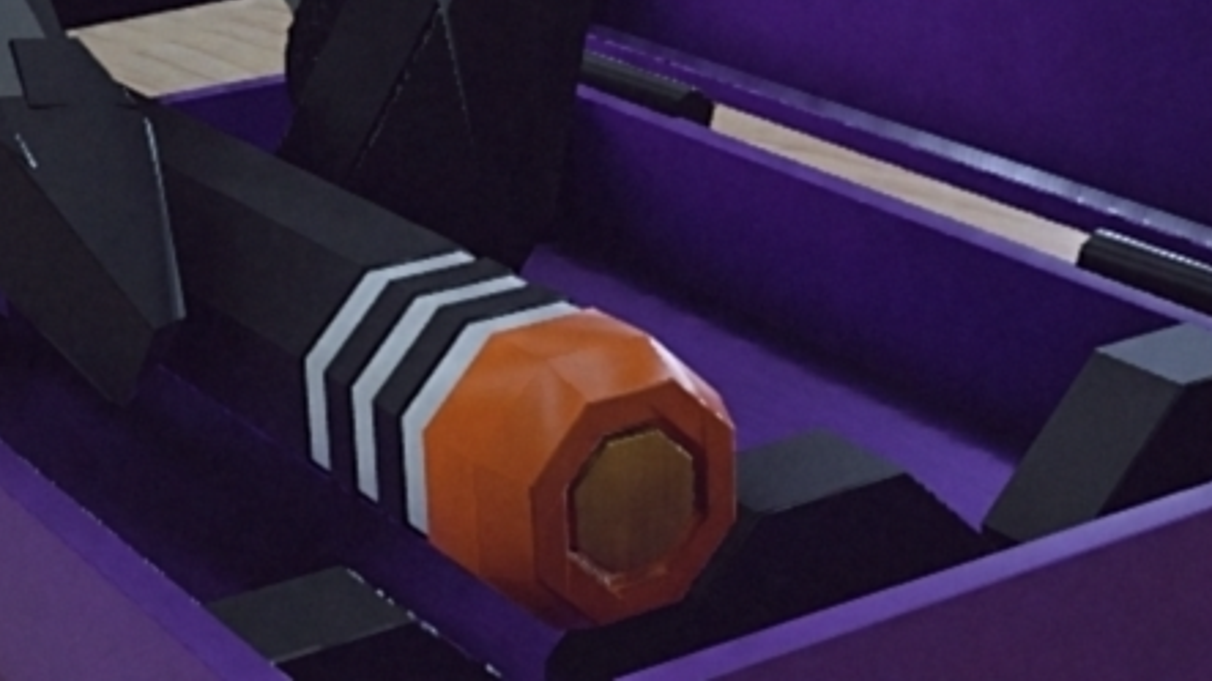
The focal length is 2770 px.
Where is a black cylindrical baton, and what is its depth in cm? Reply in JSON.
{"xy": [340, 326], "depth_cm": 22.6}
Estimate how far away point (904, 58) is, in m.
0.333
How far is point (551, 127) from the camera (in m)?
0.247
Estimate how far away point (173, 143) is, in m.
0.266
